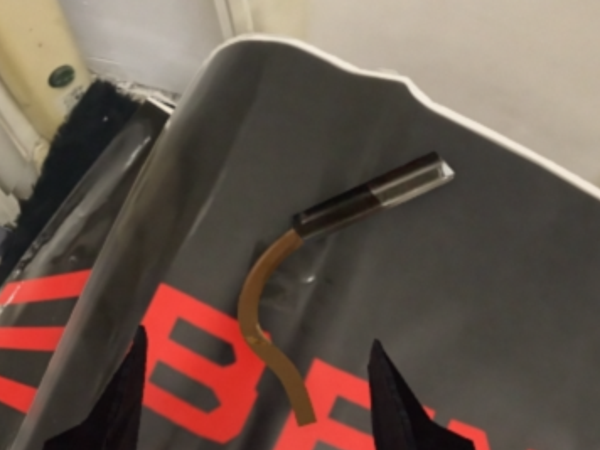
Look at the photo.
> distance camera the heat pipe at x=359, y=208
I'd estimate 9 inches.
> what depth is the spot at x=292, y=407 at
Roughly 7 inches from the viewpoint.
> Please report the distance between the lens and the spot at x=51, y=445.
3 inches.
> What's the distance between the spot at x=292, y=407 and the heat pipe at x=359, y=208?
That's roughly 4 inches.
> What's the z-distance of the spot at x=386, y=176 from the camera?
It's about 9 inches away.
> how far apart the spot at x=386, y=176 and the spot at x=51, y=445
I'd say 7 inches.
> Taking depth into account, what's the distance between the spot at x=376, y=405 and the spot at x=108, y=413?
I'd say 2 inches.
